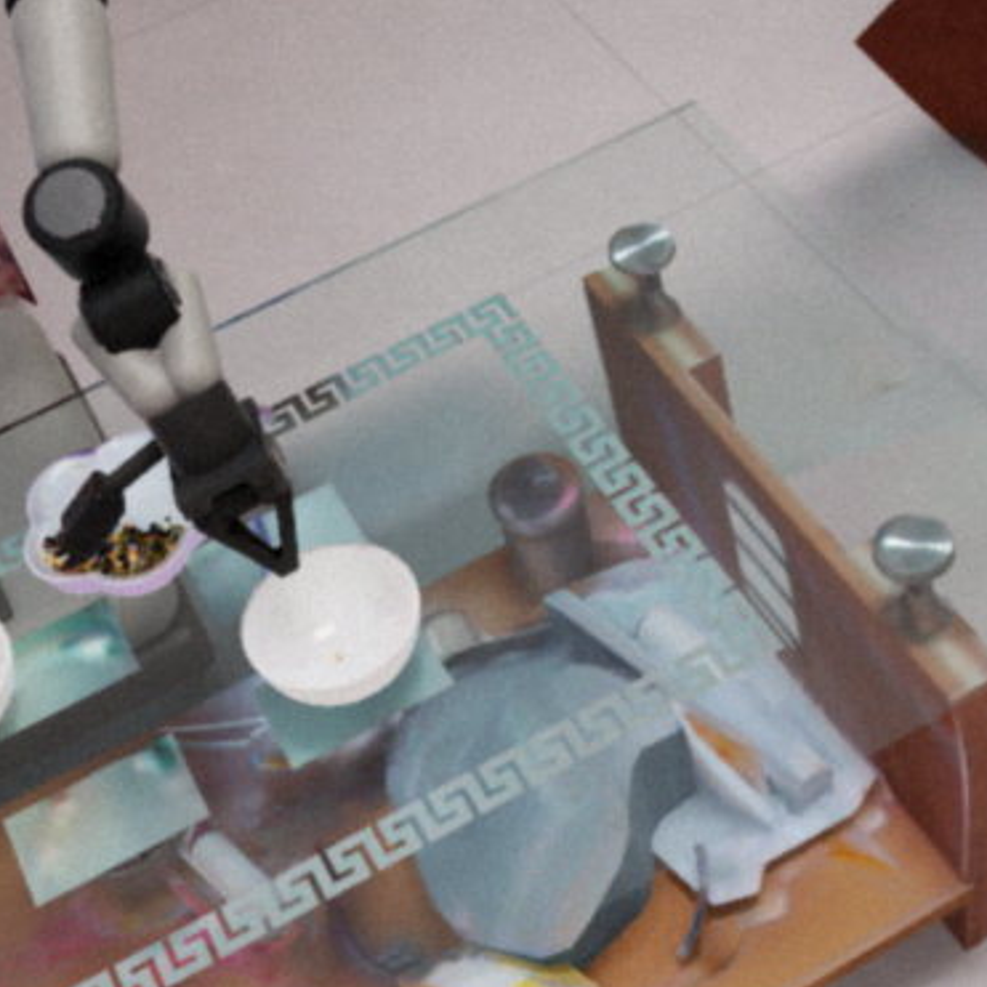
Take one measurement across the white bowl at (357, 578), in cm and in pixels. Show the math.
Physical size ≈ 12.3 cm
Edges: (242, 623), (419, 623)
Size in the image = 419 − 242 = 177 px
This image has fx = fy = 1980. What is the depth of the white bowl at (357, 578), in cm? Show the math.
Depth = focal length × physical size ÷ size in the image = 1980 × 12.3 ÷ 177 = 137.6 cm
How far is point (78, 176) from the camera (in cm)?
120.4
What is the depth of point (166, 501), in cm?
147.9
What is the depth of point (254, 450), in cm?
123.3
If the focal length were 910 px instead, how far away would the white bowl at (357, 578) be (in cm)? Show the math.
Depth = focal length × physical size ÷ size in the image = 910 × 12.3 ÷ 177 = 63.2 cm
